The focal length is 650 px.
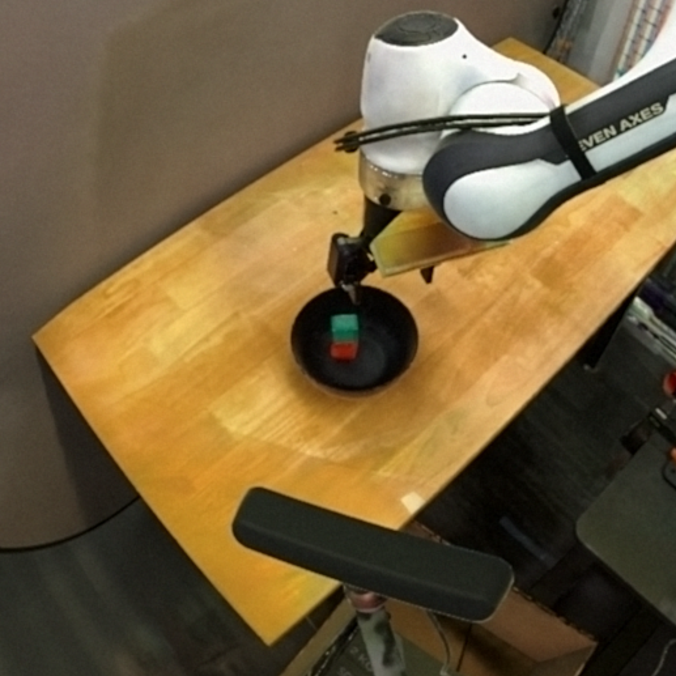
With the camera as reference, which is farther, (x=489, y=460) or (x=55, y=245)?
(x=489, y=460)

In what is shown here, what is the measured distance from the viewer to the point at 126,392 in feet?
2.983

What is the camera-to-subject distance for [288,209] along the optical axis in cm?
108.6

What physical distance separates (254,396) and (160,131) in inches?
16.20

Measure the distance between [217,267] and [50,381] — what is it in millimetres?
365

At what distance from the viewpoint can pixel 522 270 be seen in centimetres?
99.7

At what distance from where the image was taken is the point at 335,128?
1223 mm

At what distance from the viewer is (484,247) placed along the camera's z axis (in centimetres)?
59.9

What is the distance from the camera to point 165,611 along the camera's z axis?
1428mm

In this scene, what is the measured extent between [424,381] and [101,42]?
0.624 metres

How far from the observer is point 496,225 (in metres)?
0.471

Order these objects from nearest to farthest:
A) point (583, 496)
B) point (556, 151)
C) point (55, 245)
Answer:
1. point (556, 151)
2. point (55, 245)
3. point (583, 496)

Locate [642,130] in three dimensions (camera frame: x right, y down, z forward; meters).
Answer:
(0.205, -0.140, 0.391)

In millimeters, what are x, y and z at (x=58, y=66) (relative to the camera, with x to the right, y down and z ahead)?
(-351, -322, 703)

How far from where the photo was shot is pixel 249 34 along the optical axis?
35.50 inches

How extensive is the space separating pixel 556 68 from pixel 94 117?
3.272 feet

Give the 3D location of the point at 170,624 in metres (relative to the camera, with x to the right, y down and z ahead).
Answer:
(-0.404, 0.673, 1.410)

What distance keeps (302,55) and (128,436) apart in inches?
26.02

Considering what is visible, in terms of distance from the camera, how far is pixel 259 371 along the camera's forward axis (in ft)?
3.018

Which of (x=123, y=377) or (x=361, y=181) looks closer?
(x=361, y=181)

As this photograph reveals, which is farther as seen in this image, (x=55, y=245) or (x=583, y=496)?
(x=583, y=496)

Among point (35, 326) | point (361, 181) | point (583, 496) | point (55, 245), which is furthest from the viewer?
point (583, 496)

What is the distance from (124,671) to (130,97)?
1.240 metres
